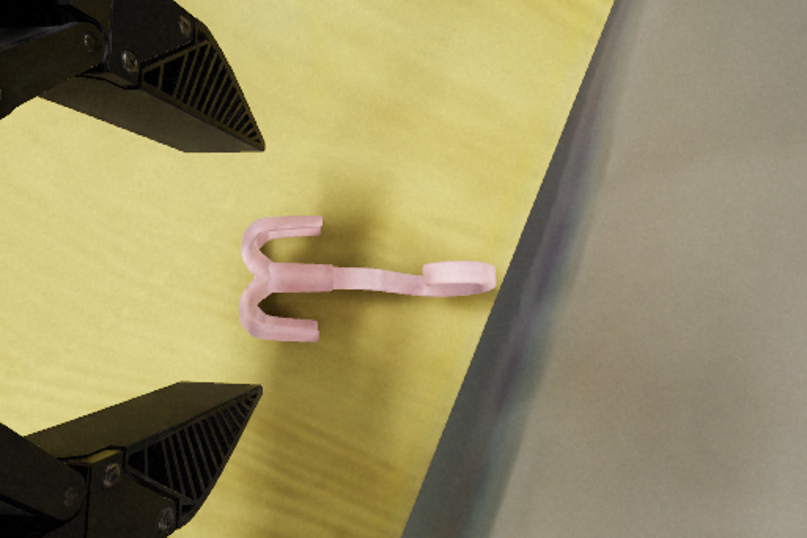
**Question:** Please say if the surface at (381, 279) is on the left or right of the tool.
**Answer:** The surface at (381, 279)? right.

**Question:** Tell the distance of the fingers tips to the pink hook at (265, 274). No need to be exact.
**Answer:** About 6 centimeters straight-line.

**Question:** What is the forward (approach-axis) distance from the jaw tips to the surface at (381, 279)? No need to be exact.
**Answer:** The surface at (381, 279): 8 centimeters.

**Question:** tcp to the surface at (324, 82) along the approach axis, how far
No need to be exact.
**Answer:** Still 10 centimeters.

